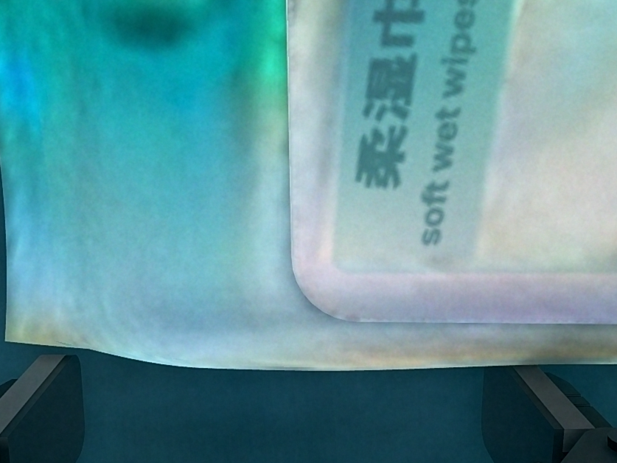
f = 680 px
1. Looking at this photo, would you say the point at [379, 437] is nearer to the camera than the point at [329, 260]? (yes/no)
No.
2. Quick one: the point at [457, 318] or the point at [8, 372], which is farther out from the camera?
The point at [8, 372].
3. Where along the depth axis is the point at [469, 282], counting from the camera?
~4.2 inches.
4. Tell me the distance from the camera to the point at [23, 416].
~4.4 inches.
